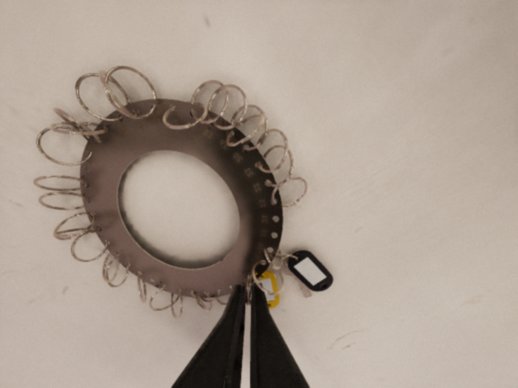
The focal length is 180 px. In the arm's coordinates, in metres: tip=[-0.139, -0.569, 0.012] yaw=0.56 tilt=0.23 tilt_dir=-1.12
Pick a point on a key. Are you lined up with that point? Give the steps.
Key: pixel (307, 291)
Spot straight below the gripper: (251, 273)
Offset right in the image ≈ 0.047 m
Offset up in the image ≈ -0.023 m
Image right, in the arm's axes = (cos(yaw), sin(yaw)) = (cos(0.56), sin(0.56)) = (0.847, 0.531)
Image up, in the arm's axes = (-sin(yaw), cos(yaw)) = (-0.531, 0.847)
Move = offset right · image right + offset up · image up = 0.047 · (0.847, 0.531) + (-0.023) · (-0.531, 0.847) = (0.052, 0.005) m
Goal = tip + move = (-0.139, -0.569) + (0.052, 0.005) = (-0.087, -0.564) m
Distance to move = √(0.052² + 0.005²) = 0.052 m
Lined up (within 0.02 m)? 0.052 ≥ 0.02, so no
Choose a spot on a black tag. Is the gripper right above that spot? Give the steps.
Black tag: pixel (314, 276)
Spot straight below the gripper: (251, 273)
Offset right in the image ≈ 0.050 m
Offset up in the image ≈ -0.002 m
Image right, in the arm's axes = (cos(yaw), sin(yaw)) = (cos(0.56), sin(0.56)) = (0.847, 0.531)
Image up, in the arm's axes = (-sin(yaw), cos(yaw)) = (-0.531, 0.847)
Move = offset right · image right + offset up · image up = 0.050 · (0.847, 0.531) + (-0.002) · (-0.531, 0.847) = (0.043, 0.025) m
Goal = tip + move = (-0.139, -0.569) + (0.043, 0.025) = (-0.096, -0.544) m
Distance to move = √(0.043² + 0.025²) = 0.050 m
Lined up (within 0.02 m)? 0.050 ≥ 0.02, so no
